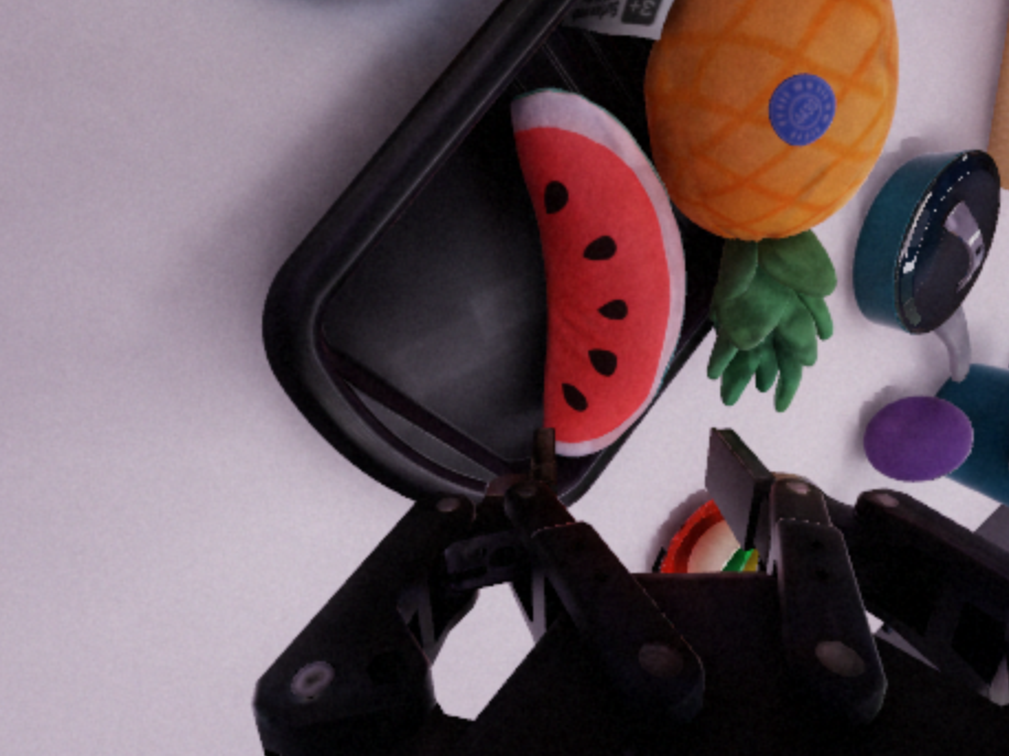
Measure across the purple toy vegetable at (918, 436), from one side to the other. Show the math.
Actual size ~ 6.4 cm
Edges: (918, 397), (918, 482)
Size in pixels = 482 - 397 = 85 px
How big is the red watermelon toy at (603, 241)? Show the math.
Actual size ~ 11.7 cm
Edges: (589, 101), (623, 434)
Size in pixels = sqrt((623 - 589)**2 + (434 - 101)**2) = 335 px
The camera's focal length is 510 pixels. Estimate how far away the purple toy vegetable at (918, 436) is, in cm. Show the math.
Distance from the camera = focal length * actual size / size in pixels = 510 * 6.4 / 85 = 38.4 cm
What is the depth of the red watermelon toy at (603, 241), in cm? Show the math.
Distance from the camera = focal length * actual size / size in pixels = 510 * 11.7 / 335 = 17.8 cm
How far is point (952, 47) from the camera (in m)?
0.30
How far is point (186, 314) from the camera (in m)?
0.16
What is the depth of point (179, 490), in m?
0.18
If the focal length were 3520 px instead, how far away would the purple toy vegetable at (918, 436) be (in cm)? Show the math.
Distance from the camera = focal length * actual size / size in pixels = 3520 * 6.4 / 85 = 265.0 cm
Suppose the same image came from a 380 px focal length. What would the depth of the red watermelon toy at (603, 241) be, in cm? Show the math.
Distance from the camera = focal length * actual size / size in pixels = 380 * 11.7 / 335 = 13.3 cm
